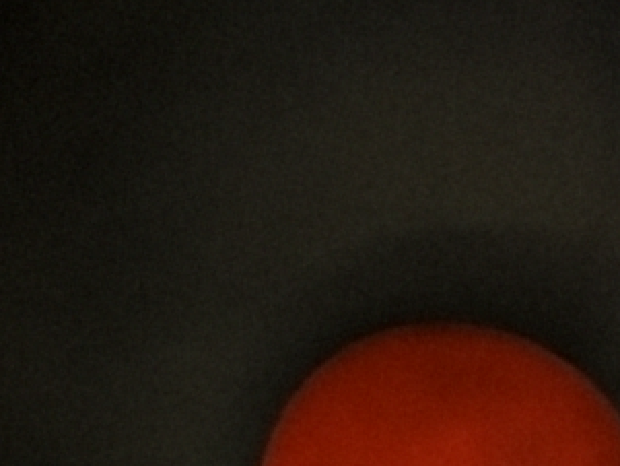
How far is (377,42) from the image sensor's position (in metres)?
0.16

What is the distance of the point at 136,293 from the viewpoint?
17.5 centimetres

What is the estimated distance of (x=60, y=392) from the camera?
178 millimetres

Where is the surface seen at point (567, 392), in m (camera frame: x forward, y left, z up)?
(0.159, -0.028, -0.017)

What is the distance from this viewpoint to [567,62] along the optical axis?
16.0 centimetres

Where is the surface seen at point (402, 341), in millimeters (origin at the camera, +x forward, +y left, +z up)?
(163, -10, -12)

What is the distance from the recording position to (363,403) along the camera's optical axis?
0.517 ft

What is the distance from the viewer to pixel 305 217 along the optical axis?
171 mm

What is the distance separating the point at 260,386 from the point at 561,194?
0.144 feet

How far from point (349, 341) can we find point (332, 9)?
43mm

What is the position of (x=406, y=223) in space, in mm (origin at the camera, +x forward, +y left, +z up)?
(171, -11, 1)

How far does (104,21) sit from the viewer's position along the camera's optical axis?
0.514 ft

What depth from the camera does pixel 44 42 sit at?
0.514 feet

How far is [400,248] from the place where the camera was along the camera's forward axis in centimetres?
17.3
